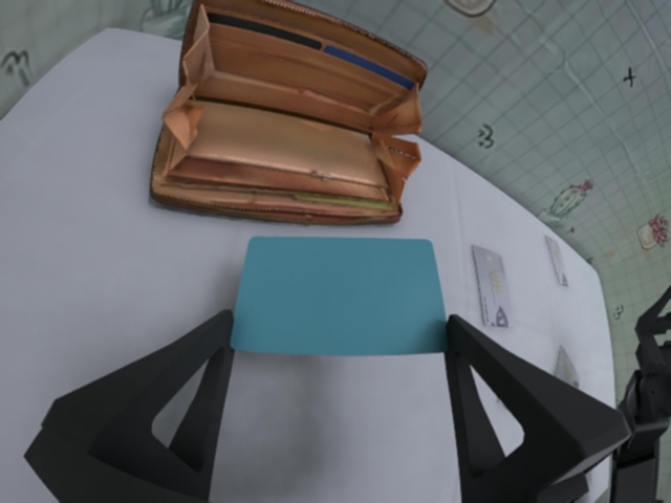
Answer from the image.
Is it more than 5.9 cm from the camera to the teal card at [401, 311]? Yes
Looking at this photo, what's the depth of the brown zip wallet at [229, 115]? 19.4 cm
Give the 3D distance separating the blue card at [394, 78] and the brown zip wallet at [229, 115]. 13.6 cm
Which of these is closer to the viewer: the blue card at [394, 78] or point [116, 149]? Point [116, 149]
